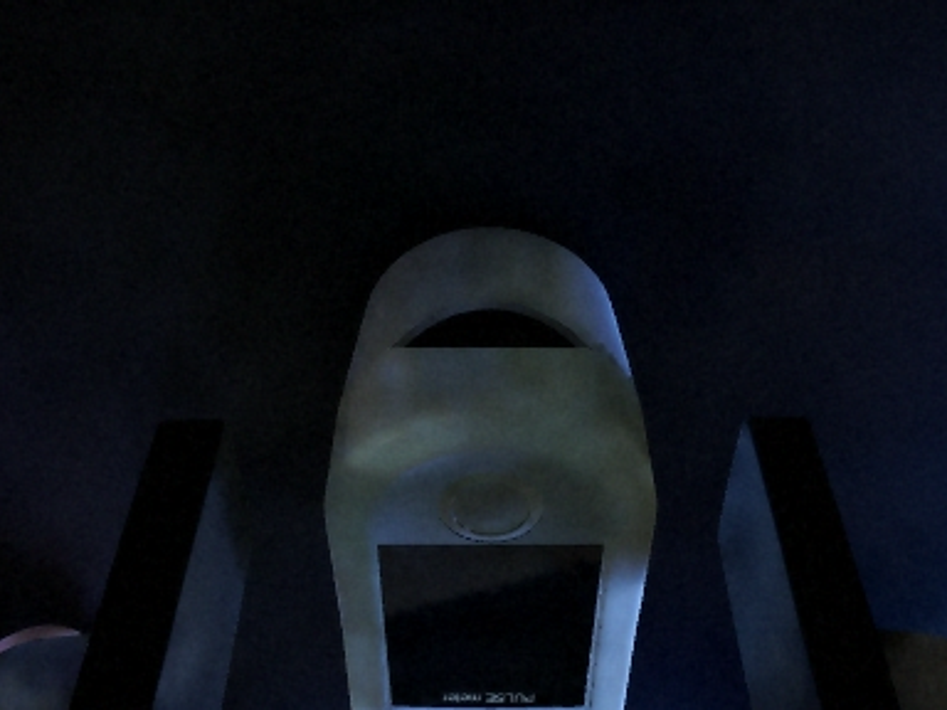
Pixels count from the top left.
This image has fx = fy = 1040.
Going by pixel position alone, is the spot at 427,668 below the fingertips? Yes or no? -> Yes.
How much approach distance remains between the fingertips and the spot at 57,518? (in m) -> The remaining forward travel before the fingers are even with the spot at 57,518 is 0.018 m.
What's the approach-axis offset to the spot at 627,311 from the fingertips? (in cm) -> The forward offset of the spot at 627,311 from the gripper's fingertips along the approach axis is 1.9 cm.
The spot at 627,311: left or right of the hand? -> Relative to the gripper, the spot at 627,311 is on the right.
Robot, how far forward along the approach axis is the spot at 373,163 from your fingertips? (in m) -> Projected onto the approach axis, the distance from the fingertips to the spot at 373,163 comes to 0.019 m.
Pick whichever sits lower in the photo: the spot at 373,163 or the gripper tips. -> In the photo, the gripper tips appear lower than the spot at 373,163.
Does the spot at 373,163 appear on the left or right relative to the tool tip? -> To line up with the spot at 373,163, the gripper must shift left.
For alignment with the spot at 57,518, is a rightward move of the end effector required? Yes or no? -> No.
